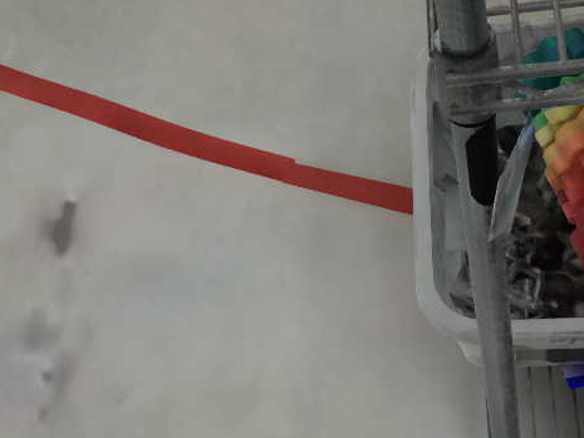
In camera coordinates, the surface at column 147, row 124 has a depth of 1.5 metres.
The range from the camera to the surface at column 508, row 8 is 0.5 metres.
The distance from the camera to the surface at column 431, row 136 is 1.1 metres.
